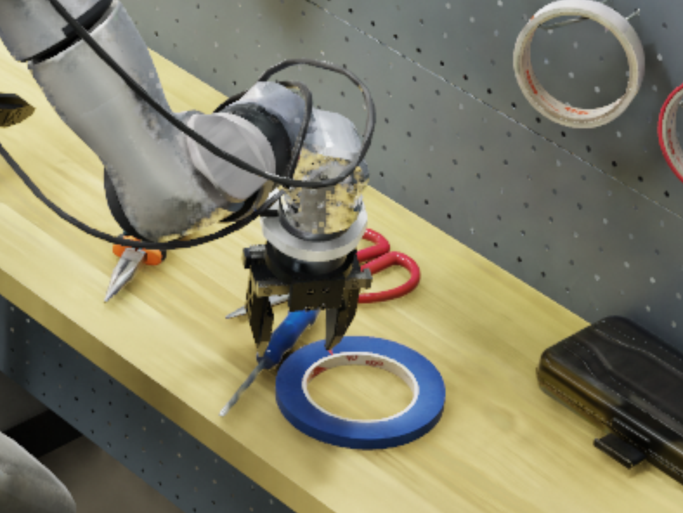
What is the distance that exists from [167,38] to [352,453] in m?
0.55

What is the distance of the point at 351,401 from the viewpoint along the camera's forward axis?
1.94m

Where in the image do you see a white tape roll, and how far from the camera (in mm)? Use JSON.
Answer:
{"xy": [574, 116], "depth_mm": 1893}

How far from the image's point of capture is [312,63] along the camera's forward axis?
1.70m

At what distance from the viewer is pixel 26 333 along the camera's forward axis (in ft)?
8.69

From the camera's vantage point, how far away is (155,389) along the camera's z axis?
1.95m

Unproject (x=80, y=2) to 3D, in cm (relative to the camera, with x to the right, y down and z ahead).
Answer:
(-14.7, -14.3, 153.6)

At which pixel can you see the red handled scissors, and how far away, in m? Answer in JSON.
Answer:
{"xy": [377, 240], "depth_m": 2.093}

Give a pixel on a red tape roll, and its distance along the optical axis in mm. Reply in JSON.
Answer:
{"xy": [676, 163], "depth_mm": 1838}

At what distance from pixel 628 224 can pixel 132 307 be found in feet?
1.21

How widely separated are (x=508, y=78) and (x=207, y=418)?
340 millimetres

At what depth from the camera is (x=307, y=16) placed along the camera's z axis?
2152 mm

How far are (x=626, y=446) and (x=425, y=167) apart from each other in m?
0.32

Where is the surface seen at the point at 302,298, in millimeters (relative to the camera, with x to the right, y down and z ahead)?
(-26, 28, 1818)

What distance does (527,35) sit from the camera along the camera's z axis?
1876 mm

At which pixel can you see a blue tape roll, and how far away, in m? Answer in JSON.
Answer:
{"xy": [312, 420], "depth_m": 1.900}

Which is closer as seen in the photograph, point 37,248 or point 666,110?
point 666,110

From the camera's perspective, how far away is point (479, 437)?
191.3 cm

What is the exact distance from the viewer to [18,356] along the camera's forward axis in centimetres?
267.5

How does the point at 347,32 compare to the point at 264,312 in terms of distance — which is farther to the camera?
the point at 347,32

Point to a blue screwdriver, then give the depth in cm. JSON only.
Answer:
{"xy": [276, 345], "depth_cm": 196.0}

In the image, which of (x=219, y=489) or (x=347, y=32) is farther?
(x=219, y=489)
